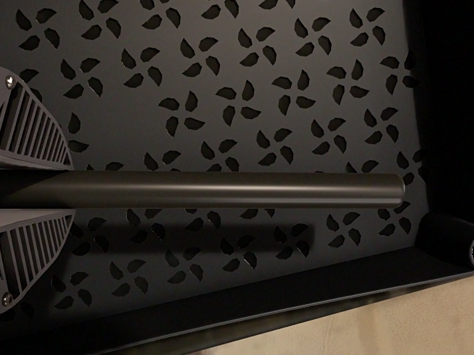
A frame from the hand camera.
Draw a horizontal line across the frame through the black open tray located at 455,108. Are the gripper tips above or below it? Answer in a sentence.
In the frame, the gripper tips are below the black open tray located at 455,108.
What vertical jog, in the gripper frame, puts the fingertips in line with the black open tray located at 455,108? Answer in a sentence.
It's 1.5 inches up in the gripper's frame.
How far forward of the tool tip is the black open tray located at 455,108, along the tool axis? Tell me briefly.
Approximately 3.6 inches.
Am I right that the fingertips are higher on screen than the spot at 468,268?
Yes.
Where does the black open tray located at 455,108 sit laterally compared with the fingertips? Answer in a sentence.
I'd say 6.4 inches to the right.
